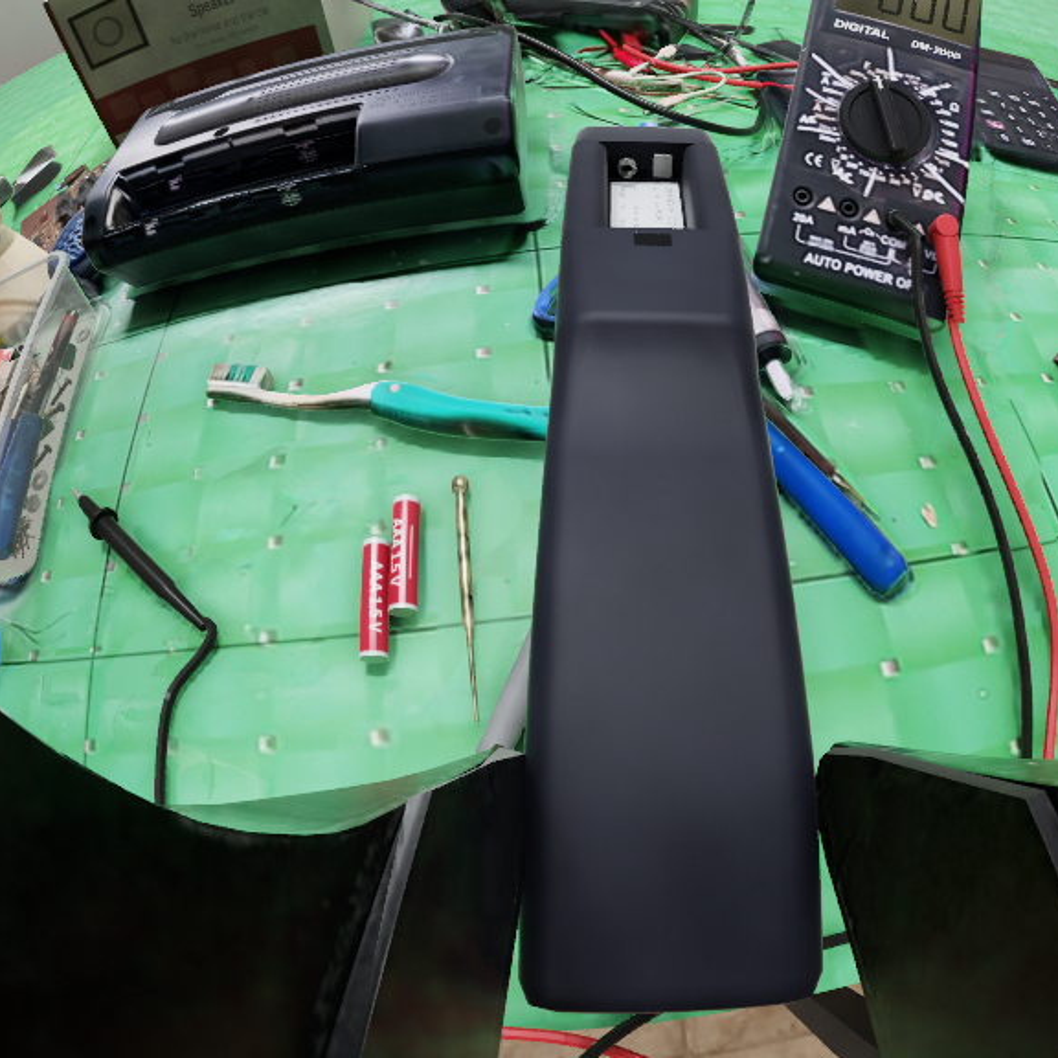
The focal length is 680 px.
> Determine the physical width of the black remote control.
45 mm
